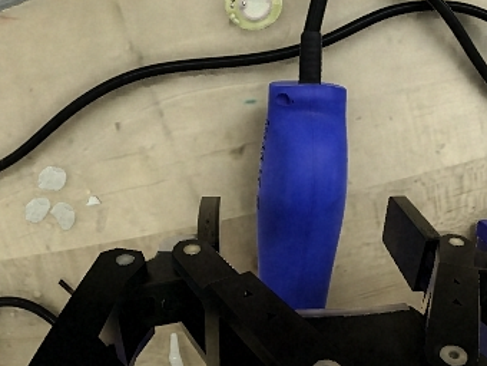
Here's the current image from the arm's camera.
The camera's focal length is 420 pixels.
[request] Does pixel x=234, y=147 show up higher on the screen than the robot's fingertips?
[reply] yes
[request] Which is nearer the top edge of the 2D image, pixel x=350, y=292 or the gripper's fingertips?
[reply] the gripper's fingertips
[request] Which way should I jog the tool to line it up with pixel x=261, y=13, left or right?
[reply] left
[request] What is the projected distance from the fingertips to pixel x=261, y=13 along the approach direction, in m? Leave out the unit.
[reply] 0.050
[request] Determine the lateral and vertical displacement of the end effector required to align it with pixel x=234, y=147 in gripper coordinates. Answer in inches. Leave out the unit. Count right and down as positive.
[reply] [-1.1, -0.6]
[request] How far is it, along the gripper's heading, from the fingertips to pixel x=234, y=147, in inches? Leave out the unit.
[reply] 1.7
